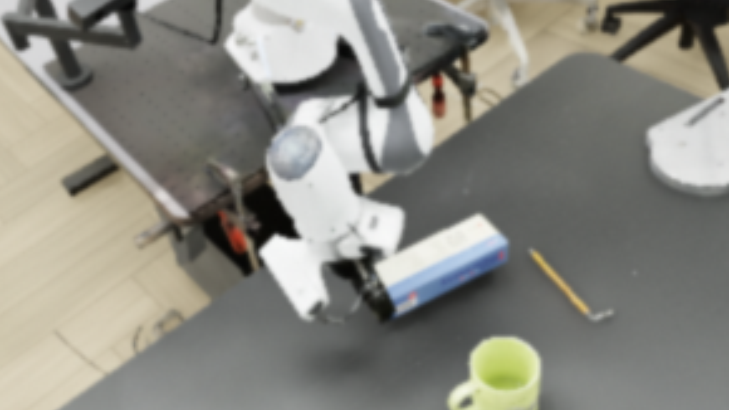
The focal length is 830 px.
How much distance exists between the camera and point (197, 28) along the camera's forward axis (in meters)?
1.657

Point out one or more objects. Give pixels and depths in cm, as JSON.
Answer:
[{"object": "yellow green mug", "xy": [509, 386], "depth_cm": 115.8}]

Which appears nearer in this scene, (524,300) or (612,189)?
(524,300)

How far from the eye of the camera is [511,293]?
50.39 inches

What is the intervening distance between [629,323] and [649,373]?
0.084 m

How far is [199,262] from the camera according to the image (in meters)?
2.165

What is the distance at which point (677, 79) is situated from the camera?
9.010ft

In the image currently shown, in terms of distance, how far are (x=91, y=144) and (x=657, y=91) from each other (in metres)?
2.012

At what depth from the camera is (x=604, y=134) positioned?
149.8cm

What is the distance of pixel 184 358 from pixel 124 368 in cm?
9.8

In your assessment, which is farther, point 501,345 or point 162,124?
point 162,124

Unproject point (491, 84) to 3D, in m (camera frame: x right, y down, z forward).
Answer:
(0.415, -0.401, 2.848)

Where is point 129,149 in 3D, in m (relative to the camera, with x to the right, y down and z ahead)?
(-0.411, -0.098, 1.412)

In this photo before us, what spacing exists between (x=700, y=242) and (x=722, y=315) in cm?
13.5

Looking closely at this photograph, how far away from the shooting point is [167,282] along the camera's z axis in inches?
94.11

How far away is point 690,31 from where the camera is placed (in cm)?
268.0

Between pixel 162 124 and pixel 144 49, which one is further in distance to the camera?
pixel 144 49

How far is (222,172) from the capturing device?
1.290 metres
